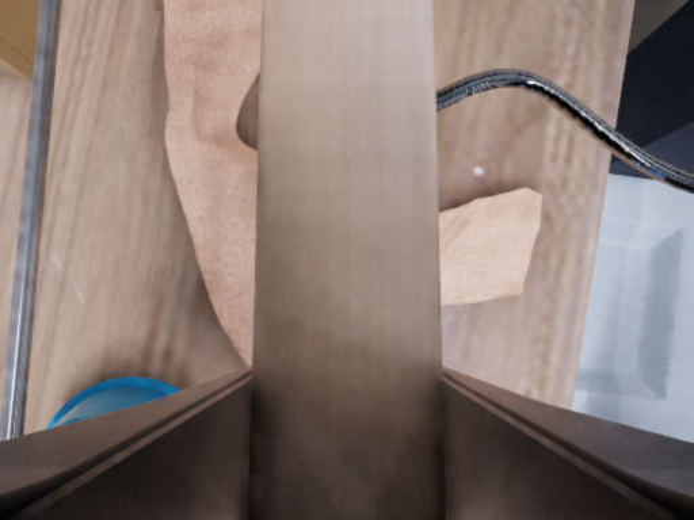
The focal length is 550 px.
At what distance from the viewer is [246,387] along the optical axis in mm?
74

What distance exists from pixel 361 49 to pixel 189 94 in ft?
0.501

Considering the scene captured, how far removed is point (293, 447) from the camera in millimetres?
76

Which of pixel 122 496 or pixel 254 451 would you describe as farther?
pixel 254 451

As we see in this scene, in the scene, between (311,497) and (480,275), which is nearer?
(311,497)

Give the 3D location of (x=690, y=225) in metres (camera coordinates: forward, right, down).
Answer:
(0.729, 0.456, -0.046)

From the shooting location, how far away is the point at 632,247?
2.481 ft

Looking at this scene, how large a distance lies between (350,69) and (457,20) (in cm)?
17.8

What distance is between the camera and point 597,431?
0.044 metres

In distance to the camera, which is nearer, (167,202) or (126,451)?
(126,451)

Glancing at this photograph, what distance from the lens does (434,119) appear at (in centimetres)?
8.4

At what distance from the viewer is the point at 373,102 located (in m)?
0.084

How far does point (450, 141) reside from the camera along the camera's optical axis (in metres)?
0.235

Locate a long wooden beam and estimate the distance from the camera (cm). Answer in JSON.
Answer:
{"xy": [331, 419], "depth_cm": 7.7}

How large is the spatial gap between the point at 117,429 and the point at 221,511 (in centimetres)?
2.5

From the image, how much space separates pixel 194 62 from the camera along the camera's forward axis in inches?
8.91

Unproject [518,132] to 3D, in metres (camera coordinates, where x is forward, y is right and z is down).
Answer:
(0.235, 0.073, -0.055)
